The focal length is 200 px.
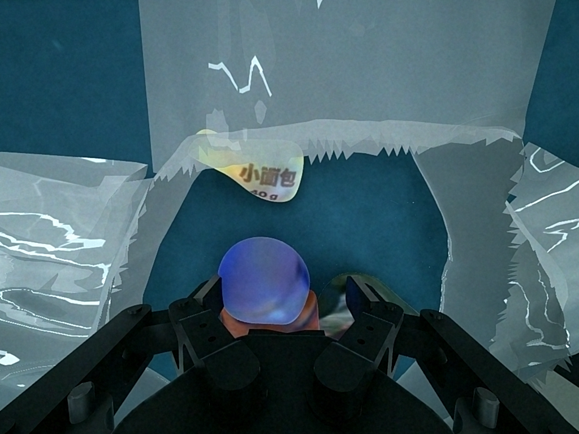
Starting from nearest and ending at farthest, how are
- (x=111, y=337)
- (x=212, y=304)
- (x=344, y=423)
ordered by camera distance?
(x=344, y=423)
(x=111, y=337)
(x=212, y=304)

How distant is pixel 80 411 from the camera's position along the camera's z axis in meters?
0.052

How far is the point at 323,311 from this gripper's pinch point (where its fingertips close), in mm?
43

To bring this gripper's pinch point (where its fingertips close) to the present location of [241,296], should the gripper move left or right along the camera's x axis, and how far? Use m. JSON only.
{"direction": "left", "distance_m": 0.028}

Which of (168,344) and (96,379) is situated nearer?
(96,379)

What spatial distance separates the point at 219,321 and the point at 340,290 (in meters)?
0.108

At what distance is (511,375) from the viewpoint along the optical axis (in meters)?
0.061

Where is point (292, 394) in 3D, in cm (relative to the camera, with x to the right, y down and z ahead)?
(0.1, 4.9, 5.5)

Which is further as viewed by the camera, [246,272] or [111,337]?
[246,272]

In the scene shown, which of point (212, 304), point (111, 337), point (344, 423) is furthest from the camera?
point (212, 304)

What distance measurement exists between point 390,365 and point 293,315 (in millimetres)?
69

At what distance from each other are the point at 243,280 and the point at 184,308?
0.037 meters

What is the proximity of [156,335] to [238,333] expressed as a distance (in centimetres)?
6.8

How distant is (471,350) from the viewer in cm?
7.1

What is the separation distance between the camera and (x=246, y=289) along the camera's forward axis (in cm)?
12.2

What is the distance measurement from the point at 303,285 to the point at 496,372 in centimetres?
9.2

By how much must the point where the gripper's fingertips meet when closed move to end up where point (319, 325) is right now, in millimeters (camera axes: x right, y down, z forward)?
(28, 42, 20)

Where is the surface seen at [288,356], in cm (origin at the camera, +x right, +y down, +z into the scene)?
(0.0, 4.7, 6.7)

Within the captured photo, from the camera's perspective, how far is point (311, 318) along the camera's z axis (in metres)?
0.151

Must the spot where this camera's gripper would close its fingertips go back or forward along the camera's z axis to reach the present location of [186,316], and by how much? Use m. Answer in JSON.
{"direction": "back", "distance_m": 0.062}

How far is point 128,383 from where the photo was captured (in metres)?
0.076

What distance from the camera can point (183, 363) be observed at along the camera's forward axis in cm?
7.5

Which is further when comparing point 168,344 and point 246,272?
point 246,272

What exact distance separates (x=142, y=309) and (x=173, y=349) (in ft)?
0.076

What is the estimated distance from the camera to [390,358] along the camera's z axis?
79 millimetres

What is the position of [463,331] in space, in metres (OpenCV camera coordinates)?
(0.070, 0.047, 0.081)

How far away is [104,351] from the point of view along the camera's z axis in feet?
0.218
